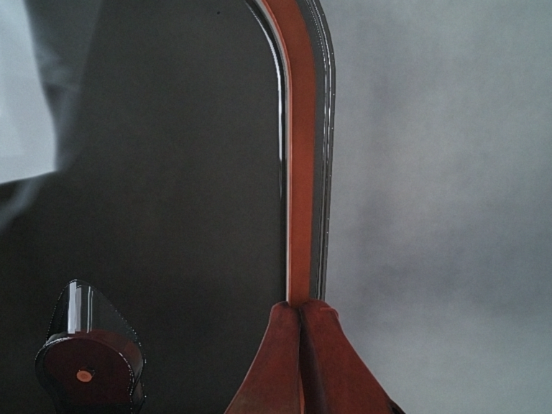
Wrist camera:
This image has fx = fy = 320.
| nearer item, the spot at (484, 68) vs the spot at (276, 330) | The spot at (276, 330) |
| nearer item, the spot at (544, 40) vs the spot at (499, 293) | The spot at (544, 40) |
| nearer item, the spot at (400, 10) vs the spot at (465, 344) | The spot at (400, 10) |
| depth to the spot at (333, 289) | 13 cm |
